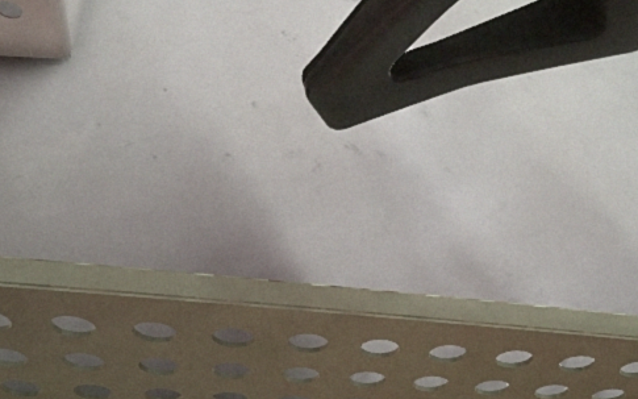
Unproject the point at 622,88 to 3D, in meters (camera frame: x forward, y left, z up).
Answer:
(0.300, -0.150, 0.054)

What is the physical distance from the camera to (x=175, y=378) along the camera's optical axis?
154 millimetres

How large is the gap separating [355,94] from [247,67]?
164mm

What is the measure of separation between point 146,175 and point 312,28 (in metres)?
0.10

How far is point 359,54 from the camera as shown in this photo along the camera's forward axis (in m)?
0.12

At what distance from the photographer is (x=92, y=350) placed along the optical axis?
0.14 meters

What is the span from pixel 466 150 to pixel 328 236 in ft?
0.24

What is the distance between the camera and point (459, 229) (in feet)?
0.80

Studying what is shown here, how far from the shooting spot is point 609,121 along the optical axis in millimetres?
286

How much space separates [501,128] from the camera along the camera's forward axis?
10.86 inches

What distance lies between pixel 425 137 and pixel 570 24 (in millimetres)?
135

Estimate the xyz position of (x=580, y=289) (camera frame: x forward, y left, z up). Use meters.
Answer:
(0.234, -0.097, -0.034)

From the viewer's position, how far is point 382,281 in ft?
0.75

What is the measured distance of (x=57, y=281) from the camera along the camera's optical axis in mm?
127

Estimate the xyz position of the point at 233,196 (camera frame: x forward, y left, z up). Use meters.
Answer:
(0.243, 0.029, 0.002)

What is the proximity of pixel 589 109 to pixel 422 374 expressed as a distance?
0.630 feet

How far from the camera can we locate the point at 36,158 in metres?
0.24
